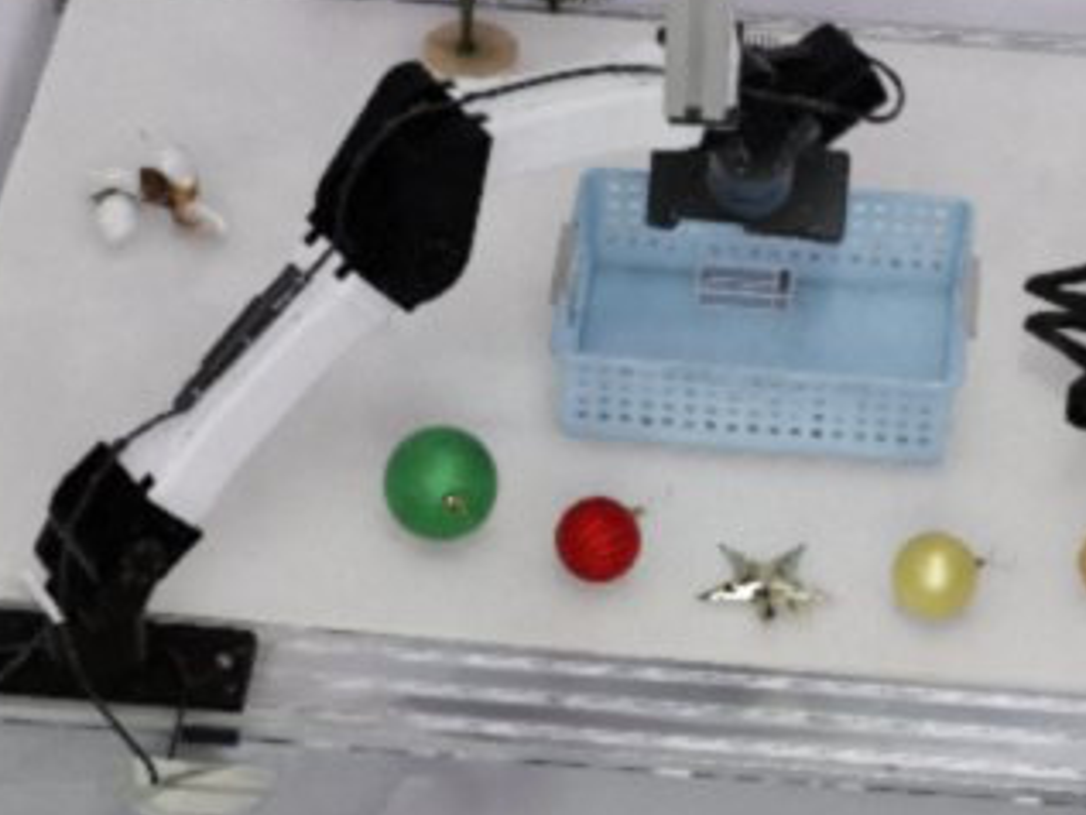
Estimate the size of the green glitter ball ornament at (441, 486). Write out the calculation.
Real size ~ 7.8 cm
Opposite edges: (441, 425), (441, 541)
Apparent size = 541 - 425 = 116 px
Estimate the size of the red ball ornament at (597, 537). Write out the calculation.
Real size ~ 5.7 cm
Opposite edges: (591, 581), (604, 496)
Apparent size = sqrt((604 - 591)**2 + (581 - 496)**2) = 86 px
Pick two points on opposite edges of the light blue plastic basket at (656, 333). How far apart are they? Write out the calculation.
Real size ~ 29.9 cm
Opposite edges: (548, 299), (976, 334)
Apparent size = sqrt((976 - 548)**2 + (334 - 299)**2) = 429 px
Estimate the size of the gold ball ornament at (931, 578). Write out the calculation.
Real size ~ 5.7 cm
Opposite edges: (911, 610), (958, 538)
Apparent size = sqrt((958 - 911)**2 + (610 - 538)**2) = 86 px
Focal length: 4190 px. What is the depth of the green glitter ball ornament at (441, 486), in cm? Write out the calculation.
Depth = focal length * real size / apparent size = 4190 * 7.8 / 116 = 281.7 cm
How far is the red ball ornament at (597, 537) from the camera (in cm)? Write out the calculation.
Depth = focal length * real size / apparent size = 4190 * 5.7 / 86 = 277.7 cm
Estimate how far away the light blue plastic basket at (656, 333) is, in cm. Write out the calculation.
Depth = focal length * real size / apparent size = 4190 * 29.9 / 429 = 292.0 cm
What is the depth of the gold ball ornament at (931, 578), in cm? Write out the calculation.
Depth = focal length * real size / apparent size = 4190 * 5.7 / 86 = 277.7 cm
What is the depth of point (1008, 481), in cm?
292.7
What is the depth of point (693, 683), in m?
2.75
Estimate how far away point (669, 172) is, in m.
2.92
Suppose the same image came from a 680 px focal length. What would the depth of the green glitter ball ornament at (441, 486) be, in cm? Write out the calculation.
Depth = focal length * real size / apparent size = 680 * 7.8 / 116 = 45.7 cm
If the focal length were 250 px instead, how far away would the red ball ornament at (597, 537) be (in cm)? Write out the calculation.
Depth = focal length * real size / apparent size = 250 * 5.7 / 86 = 16.6 cm
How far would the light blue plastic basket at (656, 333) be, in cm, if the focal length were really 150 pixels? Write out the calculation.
Depth = focal length * real size / apparent size = 150 * 29.9 / 429 = 10.5 cm
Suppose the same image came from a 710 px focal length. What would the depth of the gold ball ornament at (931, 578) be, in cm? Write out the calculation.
Depth = focal length * real size / apparent size = 710 * 5.7 / 86 = 47.1 cm
